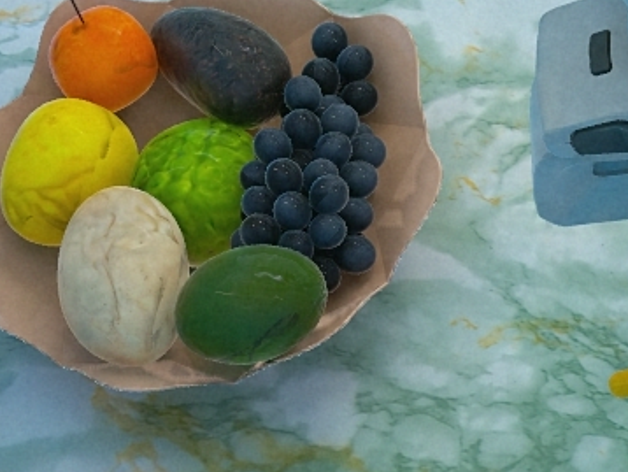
The picture puts the dark grapes located at [302, 183] at a depth of 2.14 m.
The range from the camera to the orange fruit located at [97, 67] is 2.18 m.
The camera sees the dark avocado located at [211, 57] at a depth of 2.17 m.
The distance from the camera to the spot at pixel [58, 44] comes out to 2.19 m.
Taking depth into account, the beige fruit located at [107, 271] and the dark avocado located at [211, 57] are 0.13 m apart.
The picture puts the deep green fruit located at [241, 283] at a depth of 2.08 m.
Taking depth into account, the deep green fruit located at [241, 283] and the dark grapes located at [302, 183] are 0.08 m apart.
